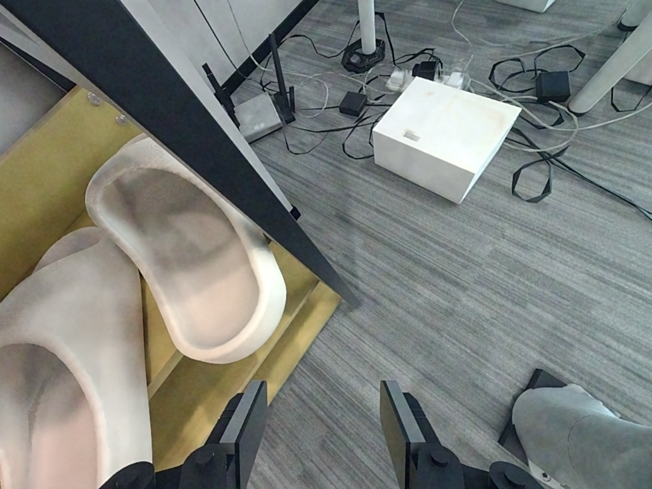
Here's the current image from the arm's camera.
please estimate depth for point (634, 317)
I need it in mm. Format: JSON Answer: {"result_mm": 534}
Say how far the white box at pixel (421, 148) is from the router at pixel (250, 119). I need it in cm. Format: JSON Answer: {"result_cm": 65.6}
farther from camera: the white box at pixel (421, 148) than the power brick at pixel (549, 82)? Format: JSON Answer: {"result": false}
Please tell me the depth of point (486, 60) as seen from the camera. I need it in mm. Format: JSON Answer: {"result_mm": 853}
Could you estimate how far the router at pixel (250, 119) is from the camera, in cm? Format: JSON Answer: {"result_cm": 95.4}
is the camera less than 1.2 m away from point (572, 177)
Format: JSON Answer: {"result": true}
